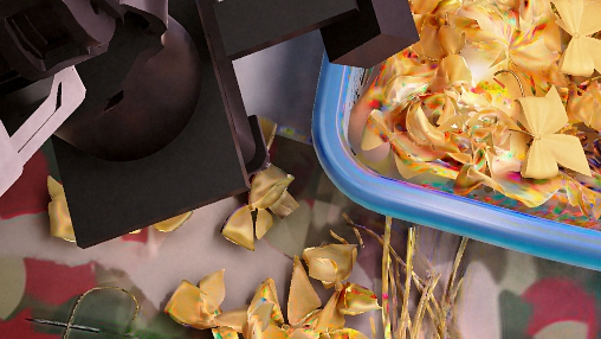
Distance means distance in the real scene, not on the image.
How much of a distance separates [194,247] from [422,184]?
105 millimetres

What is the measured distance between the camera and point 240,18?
69.5 cm

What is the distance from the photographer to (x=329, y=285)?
89.1 centimetres

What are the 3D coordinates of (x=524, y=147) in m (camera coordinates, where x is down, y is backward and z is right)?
(-0.010, -0.891, 0.099)

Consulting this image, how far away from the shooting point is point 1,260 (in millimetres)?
885

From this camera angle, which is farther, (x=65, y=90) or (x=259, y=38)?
(x=259, y=38)

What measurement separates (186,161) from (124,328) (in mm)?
195

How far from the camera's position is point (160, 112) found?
27.02 inches

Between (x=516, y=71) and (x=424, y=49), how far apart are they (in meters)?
0.04

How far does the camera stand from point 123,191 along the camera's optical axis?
71.0 centimetres

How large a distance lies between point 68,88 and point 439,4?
31.5 centimetres

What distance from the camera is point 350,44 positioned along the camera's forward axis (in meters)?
0.69

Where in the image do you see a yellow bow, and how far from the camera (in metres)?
(547, 112), 0.882 metres

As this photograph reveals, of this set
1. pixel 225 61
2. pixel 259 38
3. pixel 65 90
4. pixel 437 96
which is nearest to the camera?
pixel 65 90

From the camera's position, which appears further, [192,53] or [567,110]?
[567,110]

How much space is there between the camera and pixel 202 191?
2.300 feet

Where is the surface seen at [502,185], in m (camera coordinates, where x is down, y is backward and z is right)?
(0.007, -0.872, 0.087)

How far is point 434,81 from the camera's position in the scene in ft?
2.90
